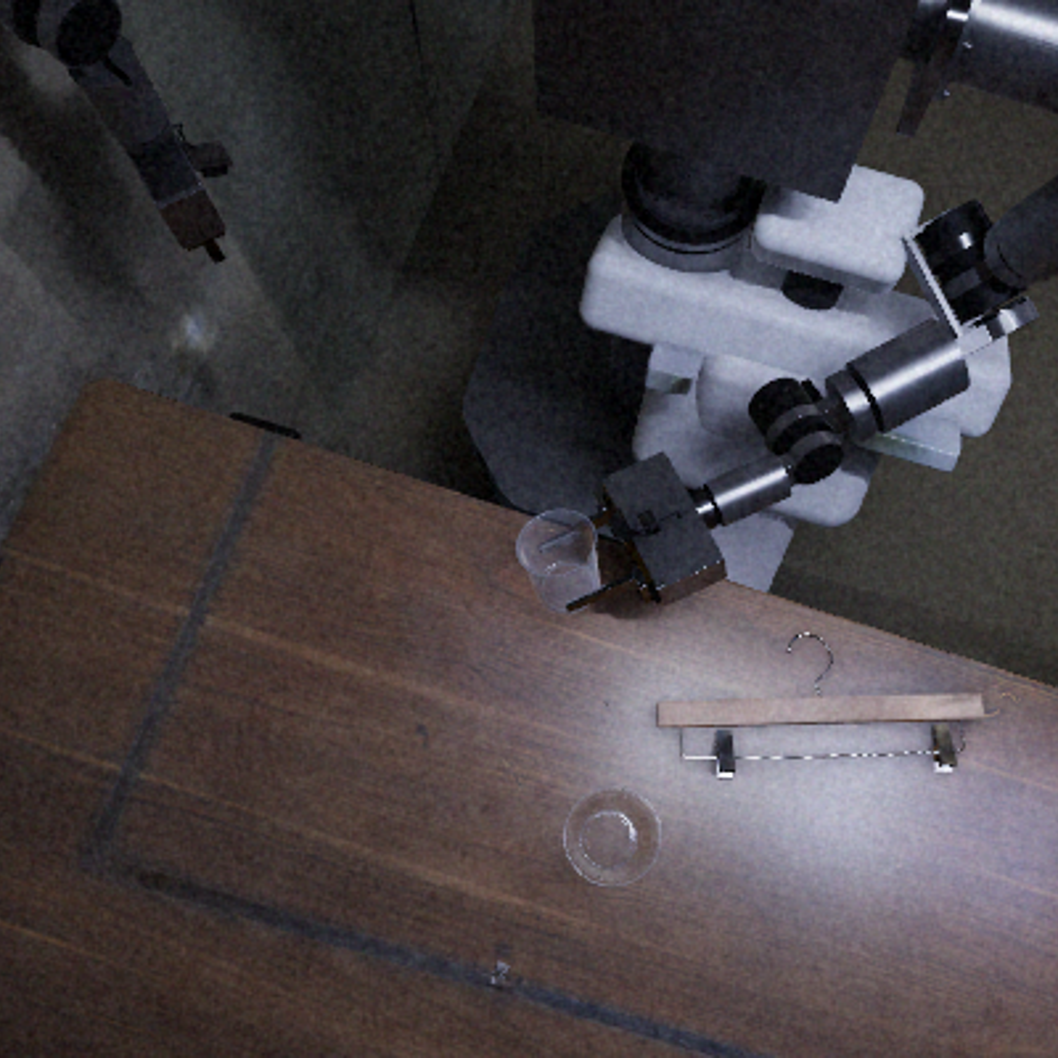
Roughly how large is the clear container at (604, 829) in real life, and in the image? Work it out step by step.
True span ≈ 9.4 cm
Opposite edges: (612, 786), (612, 888)
Apparent span = 888 - 786 = 102 px
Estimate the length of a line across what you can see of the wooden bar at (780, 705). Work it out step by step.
True span ≈ 35.5 cm
Opposite edges: (656, 710), (981, 698)
Apparent span = sqrt((981 - 656)^2 + (710 - 698)^2) = 325 px
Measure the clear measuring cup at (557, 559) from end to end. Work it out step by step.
True span ≈ 10.7 cm
Opposite edges: (554, 510), (561, 613)
Apparent span = sqrt((561 - 554)^2 + (613 - 510)^2) = 103 px
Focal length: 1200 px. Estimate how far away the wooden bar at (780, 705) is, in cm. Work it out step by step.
Distance from the camera = focal length * true span / apparent span = 1200 * 35.5 / 325 = 131.1 cm
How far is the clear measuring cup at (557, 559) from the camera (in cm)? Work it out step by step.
Distance from the camera = focal length * true span / apparent span = 1200 * 10.7 / 103 = 124.7 cm
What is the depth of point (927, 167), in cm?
252.0
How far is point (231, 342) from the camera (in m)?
1.690
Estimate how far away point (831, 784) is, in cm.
128.7
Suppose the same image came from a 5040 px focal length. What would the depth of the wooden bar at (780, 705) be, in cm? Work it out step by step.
Distance from the camera = focal length * true span / apparent span = 5040 * 35.5 / 325 = 550.5 cm
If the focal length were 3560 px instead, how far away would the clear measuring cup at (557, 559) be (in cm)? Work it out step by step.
Distance from the camera = focal length * true span / apparent span = 3560 * 10.7 / 103 = 369.8 cm
